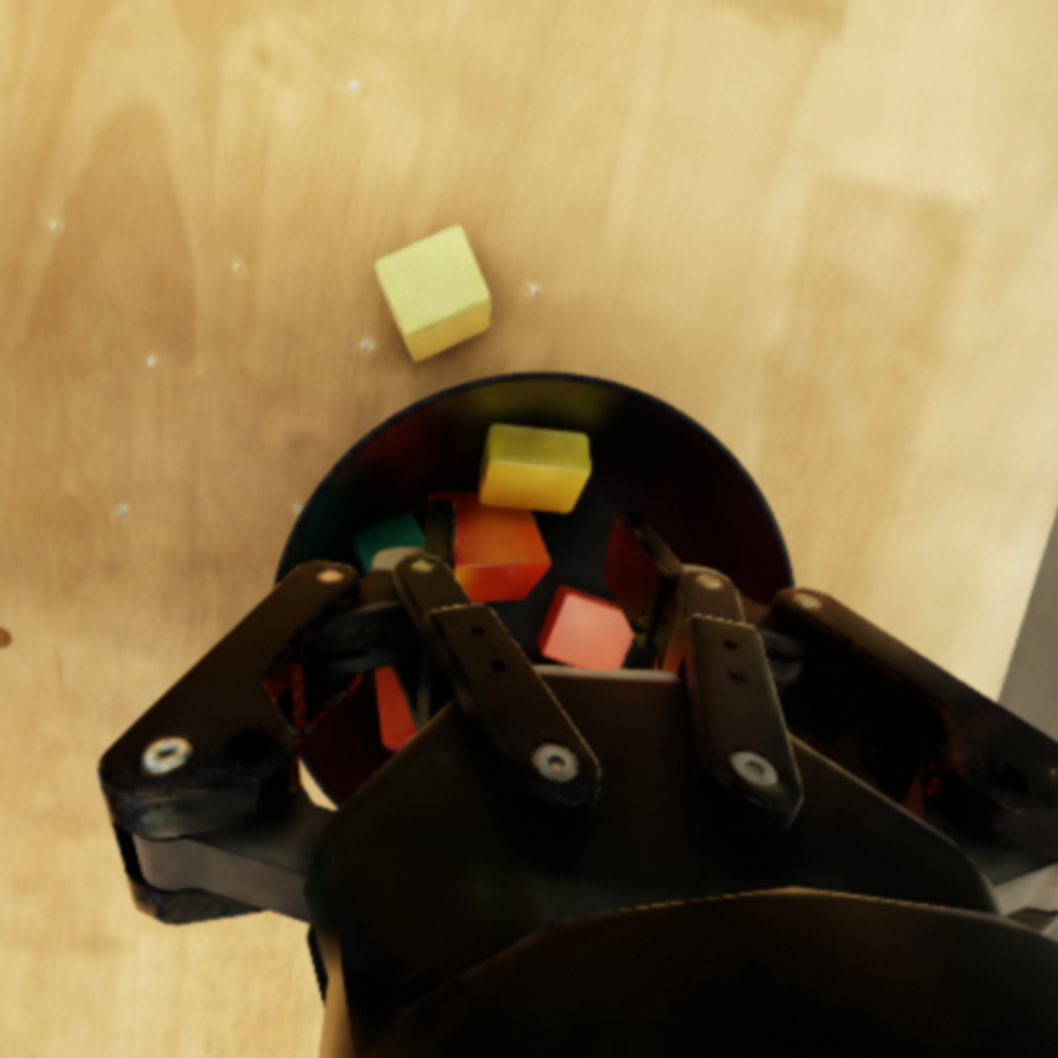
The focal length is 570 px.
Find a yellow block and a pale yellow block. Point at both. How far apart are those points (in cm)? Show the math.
Yellow block: at (507, 467), depth ≈ 20.2 cm
Pale yellow block: at (434, 315), depth ≈ 20.3 cm
Offset in the image plane ≈ 6.0 cm
Depth offset = 20.3 − 20.2 = 0.1 cm
Straight-line distance = √(offset in the image plane² + depth offset²) = √(6.0² + 0.1²) = 6.0 cm
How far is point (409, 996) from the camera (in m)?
0.052
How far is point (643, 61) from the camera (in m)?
0.221
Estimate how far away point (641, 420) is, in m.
0.189
